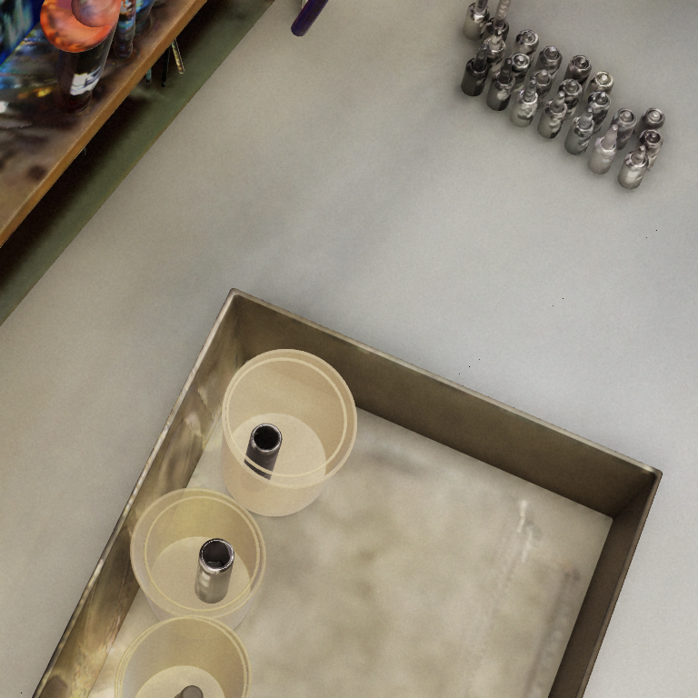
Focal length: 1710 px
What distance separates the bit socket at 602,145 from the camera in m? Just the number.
0.994
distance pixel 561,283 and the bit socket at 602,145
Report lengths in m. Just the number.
0.087
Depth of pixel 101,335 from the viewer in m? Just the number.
0.929
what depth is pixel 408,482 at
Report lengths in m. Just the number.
0.907
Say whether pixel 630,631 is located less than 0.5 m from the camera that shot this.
No
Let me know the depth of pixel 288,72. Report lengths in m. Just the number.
1.020
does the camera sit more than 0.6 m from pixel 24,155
Yes
